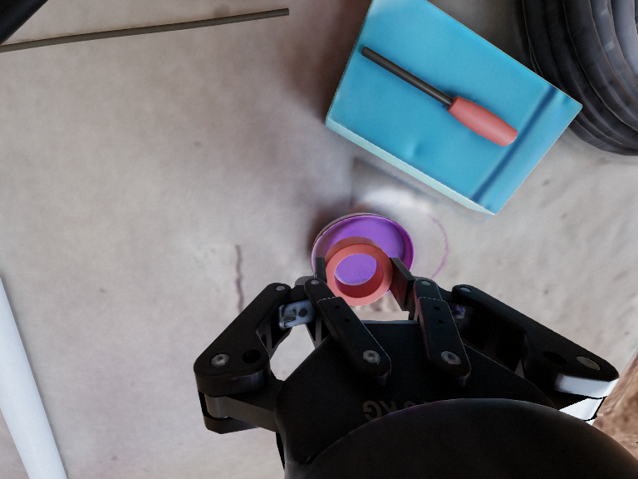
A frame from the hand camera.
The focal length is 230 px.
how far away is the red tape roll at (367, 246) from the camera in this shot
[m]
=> ~0.152 m
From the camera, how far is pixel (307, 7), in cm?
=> ~16.7 cm
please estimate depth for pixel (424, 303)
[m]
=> ~0.100 m
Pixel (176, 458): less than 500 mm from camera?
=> Yes
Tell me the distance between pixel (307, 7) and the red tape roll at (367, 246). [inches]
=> ~7.1 in
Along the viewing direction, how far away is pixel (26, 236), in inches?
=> ~8.6 in
